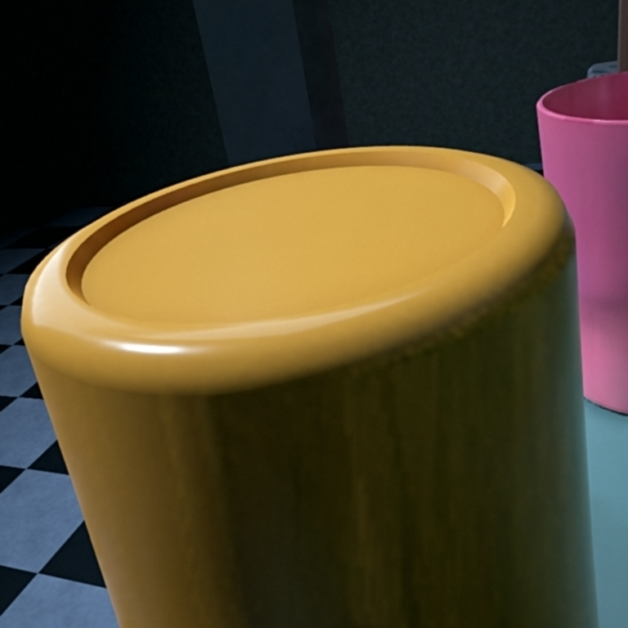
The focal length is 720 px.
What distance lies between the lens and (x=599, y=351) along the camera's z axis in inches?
9.97

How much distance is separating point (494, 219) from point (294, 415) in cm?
2.8

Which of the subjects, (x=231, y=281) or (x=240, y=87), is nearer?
(x=231, y=281)

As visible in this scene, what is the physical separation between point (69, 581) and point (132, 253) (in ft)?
4.924

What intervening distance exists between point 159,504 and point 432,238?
32 millimetres

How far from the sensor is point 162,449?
52 mm

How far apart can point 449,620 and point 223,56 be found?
1.100 ft

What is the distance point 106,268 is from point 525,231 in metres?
0.039

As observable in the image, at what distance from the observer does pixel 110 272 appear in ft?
0.224

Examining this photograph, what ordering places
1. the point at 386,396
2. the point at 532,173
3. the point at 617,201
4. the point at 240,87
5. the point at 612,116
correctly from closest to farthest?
1. the point at 386,396
2. the point at 532,173
3. the point at 617,201
4. the point at 612,116
5. the point at 240,87

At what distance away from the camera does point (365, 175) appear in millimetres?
83

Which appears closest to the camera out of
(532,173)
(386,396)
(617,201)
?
(386,396)

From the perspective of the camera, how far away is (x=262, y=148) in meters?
0.369

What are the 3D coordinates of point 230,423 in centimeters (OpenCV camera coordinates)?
(-0.6, 0.7, 4.9)

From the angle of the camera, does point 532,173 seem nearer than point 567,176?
Yes

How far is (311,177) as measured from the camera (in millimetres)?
86

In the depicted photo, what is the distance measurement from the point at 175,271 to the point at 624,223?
19.2cm

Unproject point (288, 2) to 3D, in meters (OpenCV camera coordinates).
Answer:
(-0.012, -0.143, 0.329)

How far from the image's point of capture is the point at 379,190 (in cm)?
7.7

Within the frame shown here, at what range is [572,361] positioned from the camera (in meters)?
0.062

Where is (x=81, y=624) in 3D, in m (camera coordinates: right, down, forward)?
(-0.423, 0.564, 1.299)

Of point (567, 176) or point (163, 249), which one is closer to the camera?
point (163, 249)

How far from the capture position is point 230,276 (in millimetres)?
63
